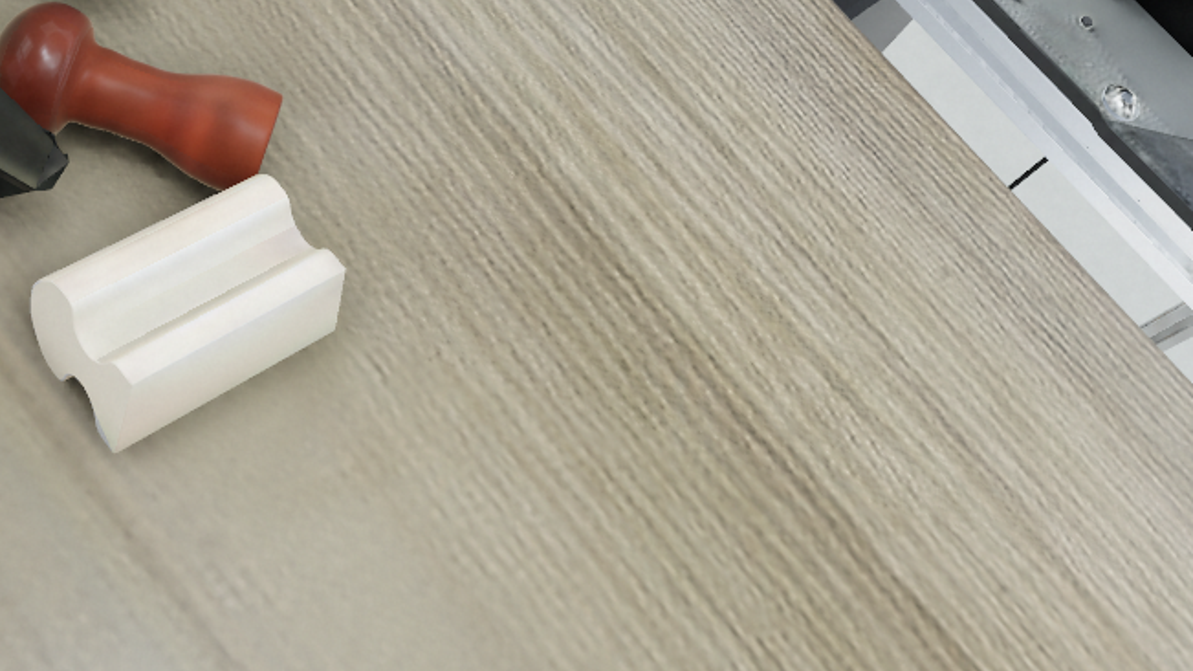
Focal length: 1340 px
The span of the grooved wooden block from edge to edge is 54 mm.
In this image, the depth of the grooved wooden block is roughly 257 mm.
